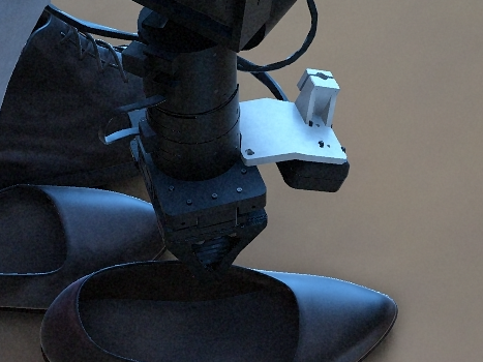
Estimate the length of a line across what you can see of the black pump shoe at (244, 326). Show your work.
True span ≈ 24.8 cm
Opposite edges: (40, 328), (392, 326)
Span in pixels = sqrt((392 - 40)^2 + (328 - 326)^2) = 352 px
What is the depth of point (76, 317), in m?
0.846
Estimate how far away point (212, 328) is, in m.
0.924
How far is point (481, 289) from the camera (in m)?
0.975
